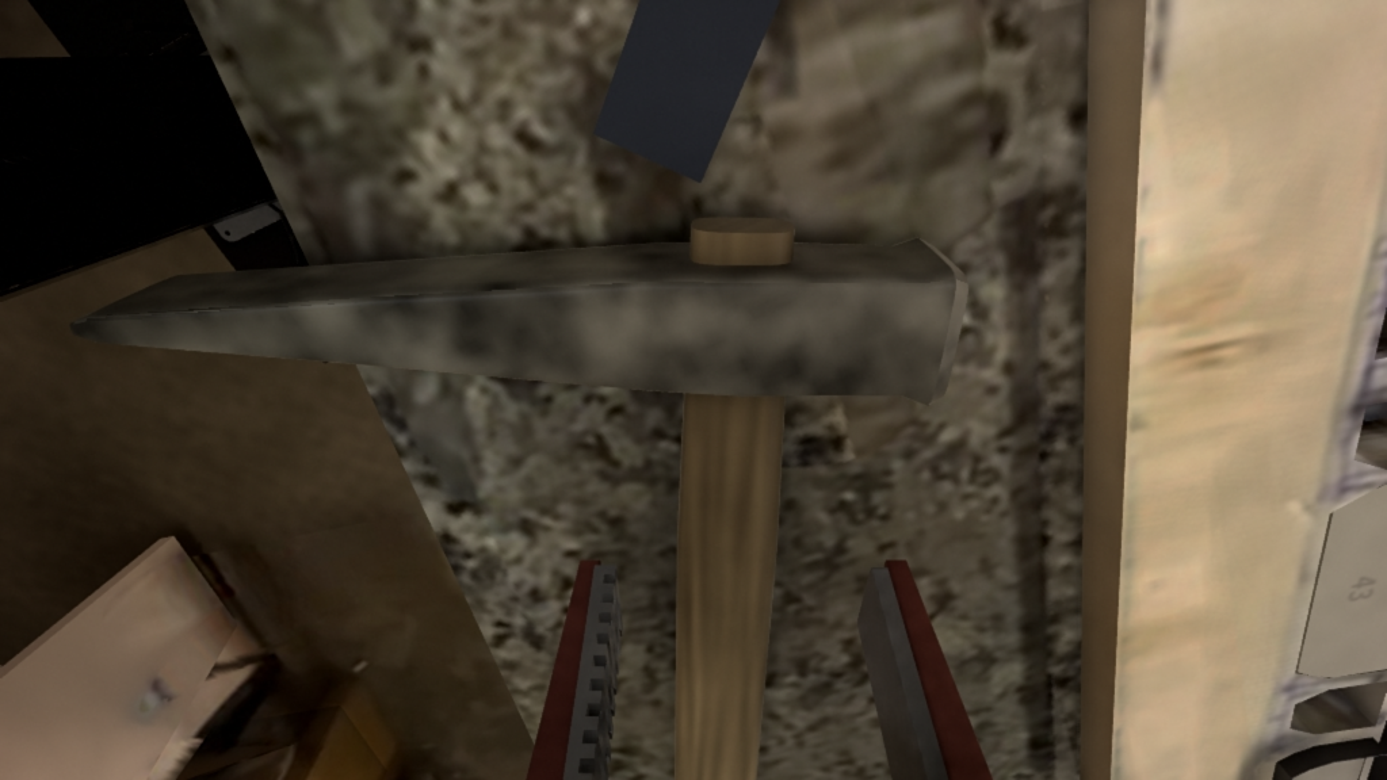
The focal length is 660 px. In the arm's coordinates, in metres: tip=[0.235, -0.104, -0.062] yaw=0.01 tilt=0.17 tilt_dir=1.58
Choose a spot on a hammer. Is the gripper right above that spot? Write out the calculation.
Hammer: pixel (681, 306)
Spot straight below the gripper: (734, 510)
Error right in the picture ≈ -0.011 m
Error up in the picture ≈ 0.052 m
Picture right, in the arm's axes = (cos(yaw), sin(yaw)) = (cos(0.01), sin(0.01)) = (1.000, 0.010)
Picture up, in the arm's axes = (-sin(yaw), cos(yaw)) = (-0.010, 1.000)
Move = error right × picture right + error up × picture up = -0.011 × (1.000, 0.010) + 0.052 × (-0.010, 1.000) = (-0.012, 0.052) m
Target = tip + move = (0.235, -0.104) + (-0.012, 0.052) = (0.223, -0.052) m
Distance to move = √((-0.012)² + 0.052²) = 0.053 m
Lined up (within 0.02 m)? 0.053 ≥ 0.02, so no
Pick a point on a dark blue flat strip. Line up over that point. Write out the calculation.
Dark blue flat strip: pixel (652, 106)
Spot straight below the gripper: (734, 510)
Error right in the picture ≈ -0.017 m
Error up in the picture ≈ 0.084 m
Picture right, in the arm's axes = (cos(yaw), sin(yaw)) = (cos(0.01), sin(0.01)) = (1.000, 0.010)
Picture up, in the arm's axes = (-sin(yaw), cos(yaw)) = (-0.010, 1.000)
Move = error right × picture right + error up × picture up = -0.017 × (1.000, 0.010) + 0.084 × (-0.010, 1.000) = (-0.018, 0.084) m
Target = tip + move = (0.235, -0.104) + (-0.018, 0.084) = (0.217, -0.020) m
Distance to move = √((-0.018)² + 0.084²) = 0.086 m
Lined up before the move (within 0.02 m)? 0.086 ≥ 0.02, so no
